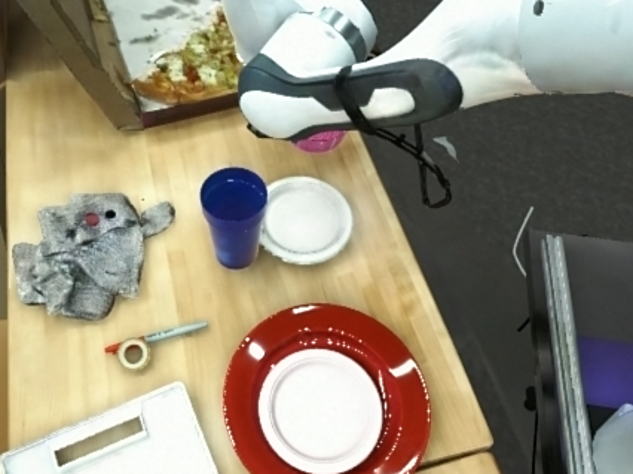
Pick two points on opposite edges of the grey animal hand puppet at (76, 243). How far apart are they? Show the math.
Physical size: about 16.2 cm
Edge pixels: (41, 228), (141, 273)
Apparent size = sqrt((141 - 41)^2 + (273 - 228)^2) = 110 px
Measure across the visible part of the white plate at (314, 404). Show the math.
Physical size: about 15.4 cm
Edge pixels: (258, 412), (381, 412)
Apparent size = 381 - 258 = 123 px
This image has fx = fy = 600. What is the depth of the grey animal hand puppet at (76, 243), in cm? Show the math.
Depth = focal length * physical size / apparent size = 600 * 16.2 / 110 = 88.4 cm
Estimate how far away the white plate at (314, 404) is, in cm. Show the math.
Depth = focal length * physical size / apparent size = 600 * 15.4 / 123 = 75.1 cm
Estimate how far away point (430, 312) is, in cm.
84.4
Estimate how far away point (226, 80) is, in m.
1.077
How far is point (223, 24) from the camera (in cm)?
116.9
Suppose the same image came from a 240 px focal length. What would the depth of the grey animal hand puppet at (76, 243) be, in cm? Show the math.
Depth = focal length * physical size / apparent size = 240 * 16.2 / 110 = 35.3 cm
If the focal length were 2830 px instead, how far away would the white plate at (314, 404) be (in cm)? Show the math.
Depth = focal length * physical size / apparent size = 2830 * 15.4 / 123 = 354.3 cm
